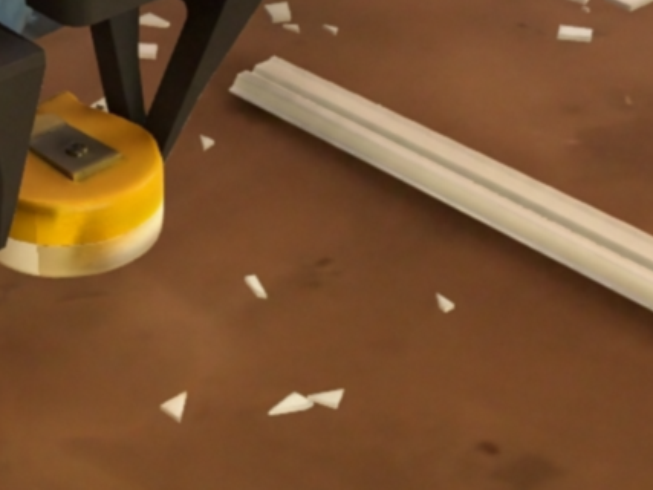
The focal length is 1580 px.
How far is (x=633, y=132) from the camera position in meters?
0.557

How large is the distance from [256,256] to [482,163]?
80 millimetres

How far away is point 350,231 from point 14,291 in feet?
0.353

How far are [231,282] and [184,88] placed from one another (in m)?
0.069

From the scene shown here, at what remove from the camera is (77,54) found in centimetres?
58.6

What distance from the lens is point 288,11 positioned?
2.020ft

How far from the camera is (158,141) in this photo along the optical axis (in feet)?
1.470

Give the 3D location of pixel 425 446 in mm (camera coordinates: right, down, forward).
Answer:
(26, 53, 418)

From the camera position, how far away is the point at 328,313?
18.24 inches

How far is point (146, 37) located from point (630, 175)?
189mm

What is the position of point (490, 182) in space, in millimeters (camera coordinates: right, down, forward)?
(50, -19, 500)

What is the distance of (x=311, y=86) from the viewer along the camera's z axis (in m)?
0.549

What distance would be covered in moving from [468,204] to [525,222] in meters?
0.020

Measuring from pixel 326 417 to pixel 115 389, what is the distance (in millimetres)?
58

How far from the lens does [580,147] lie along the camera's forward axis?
547 millimetres

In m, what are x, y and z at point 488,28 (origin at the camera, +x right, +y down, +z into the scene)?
(0.061, -0.082, 0.616)

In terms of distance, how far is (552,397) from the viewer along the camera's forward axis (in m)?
0.438

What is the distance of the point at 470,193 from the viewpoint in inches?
19.53
